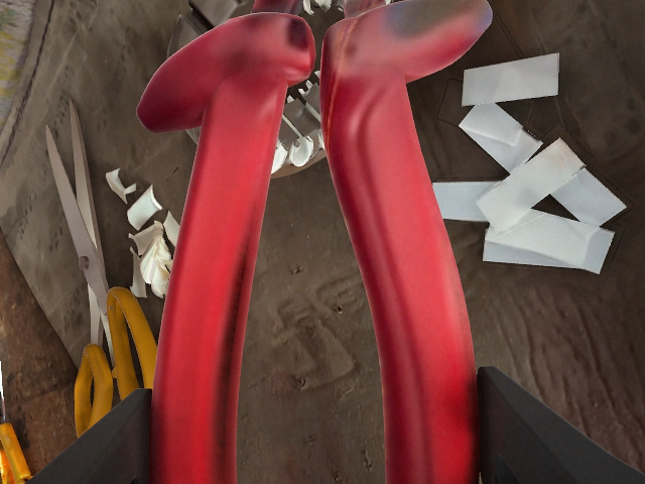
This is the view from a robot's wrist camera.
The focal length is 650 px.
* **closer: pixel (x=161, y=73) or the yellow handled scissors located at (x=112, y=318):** pixel (x=161, y=73)
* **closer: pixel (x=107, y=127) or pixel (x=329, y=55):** pixel (x=329, y=55)
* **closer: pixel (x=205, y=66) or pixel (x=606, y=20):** pixel (x=205, y=66)
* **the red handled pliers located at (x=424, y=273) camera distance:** 10.5 cm
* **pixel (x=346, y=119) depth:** 10.6 cm
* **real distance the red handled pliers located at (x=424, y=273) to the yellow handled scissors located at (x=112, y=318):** 32.3 cm
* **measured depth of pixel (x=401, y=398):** 10.6 cm
